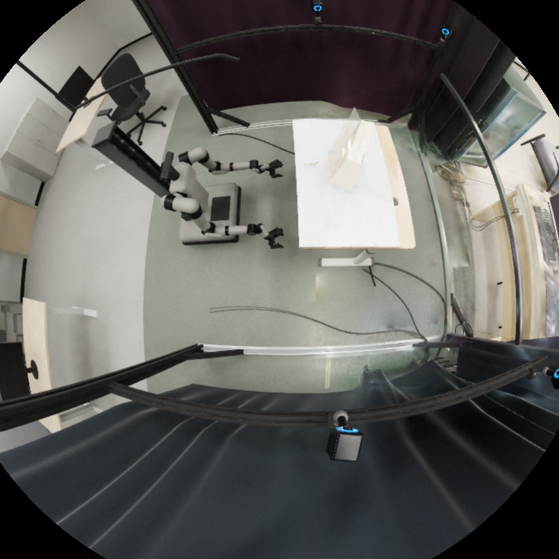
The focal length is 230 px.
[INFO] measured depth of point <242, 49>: 111.4 centimeters.
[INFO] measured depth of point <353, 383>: 158.3 centimeters.
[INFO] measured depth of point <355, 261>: 156.2 centimeters.
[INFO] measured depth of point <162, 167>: 98.3 centimeters.
